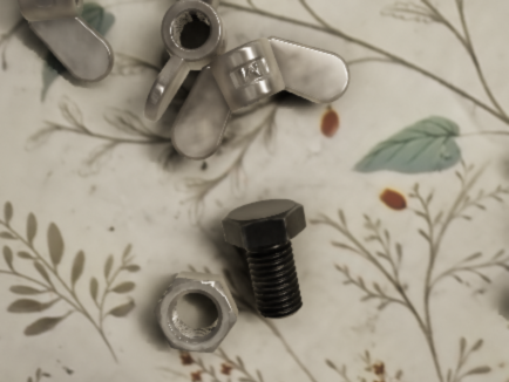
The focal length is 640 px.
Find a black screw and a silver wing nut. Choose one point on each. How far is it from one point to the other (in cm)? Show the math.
Black screw: pixel (278, 285), depth ≈ 19.0 cm
Silver wing nut: pixel (202, 111), depth ≈ 18.8 cm
Gap across the image ≈ 5.6 cm
Depth gap = 19.0 − 18.8 = 0.2 cm
Total distance = √(gap across the image² + depth gap²) = √(5.6² + 0.2²) = 5.6 cm
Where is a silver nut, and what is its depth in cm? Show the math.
Pixel: (208, 282)
Opposite edges: (172, 347), (222, 276)
Span in pixels = √((222 − 172)² + (347 − 276)²) = 87 px
Physical span ≈ 2.7 cm
Distance from the camera = focal length × physical span / span in pixels = 640 × 2.7 / 87 = 19.9 cm
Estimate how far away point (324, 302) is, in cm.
20.6
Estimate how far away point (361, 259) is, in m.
0.20
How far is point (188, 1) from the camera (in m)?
0.18
